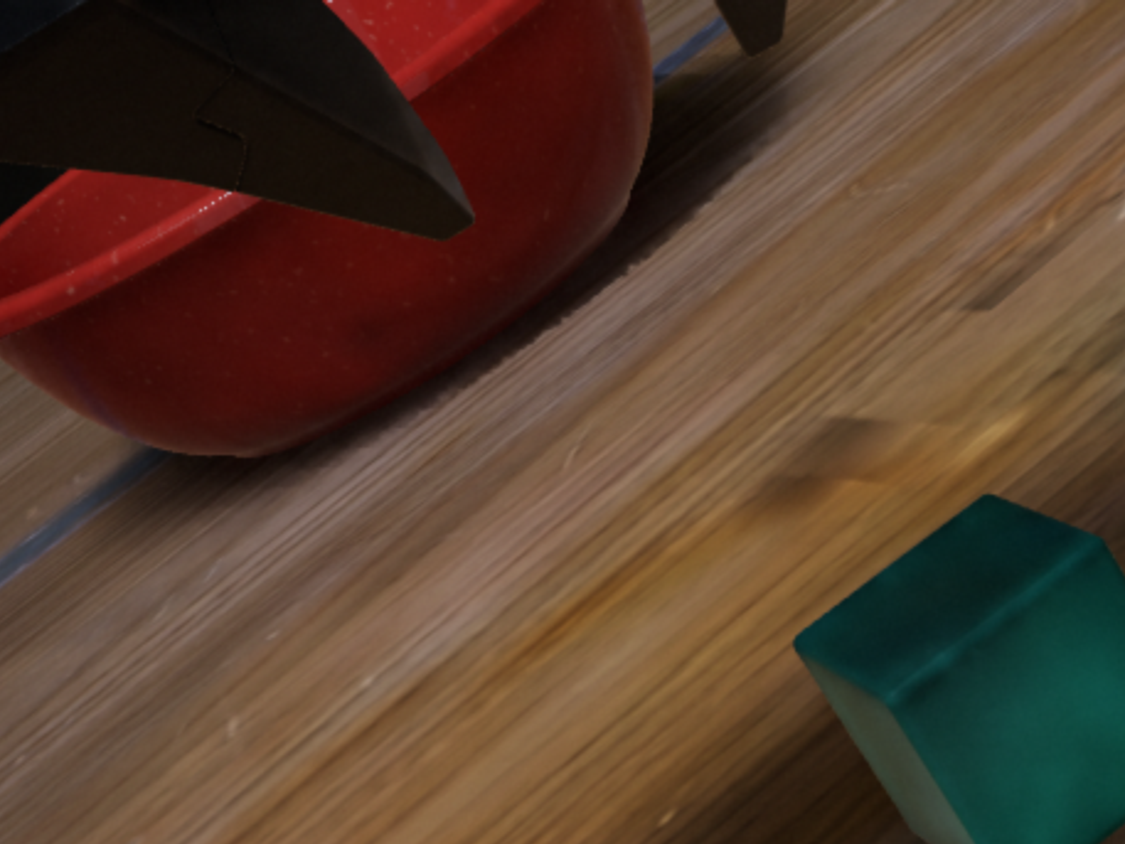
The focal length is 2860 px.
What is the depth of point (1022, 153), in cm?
45.5
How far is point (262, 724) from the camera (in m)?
0.421
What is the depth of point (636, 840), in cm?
31.8
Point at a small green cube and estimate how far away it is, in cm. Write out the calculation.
Pixel: (1030, 727)
Edges: (907, 551), (1117, 830)
Apparent size = sqrt((1117 - 907)^2 + (830 - 551)^2) = 349 px
Physical size ≈ 3.4 cm
Distance = focal length * physical size / apparent size = 2860 * 3.4 / 349 = 27.9 cm
